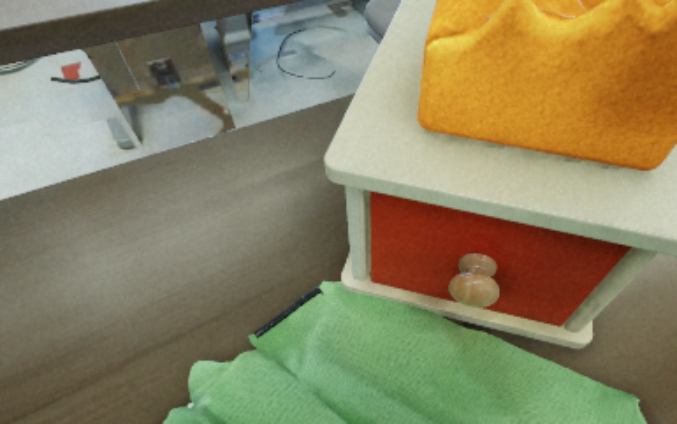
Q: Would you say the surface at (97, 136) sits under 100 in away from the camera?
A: yes
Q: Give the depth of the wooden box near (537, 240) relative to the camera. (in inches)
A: approximately 6.8 in
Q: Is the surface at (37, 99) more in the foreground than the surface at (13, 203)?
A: no
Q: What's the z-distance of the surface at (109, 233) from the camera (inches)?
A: approximately 11.8 in
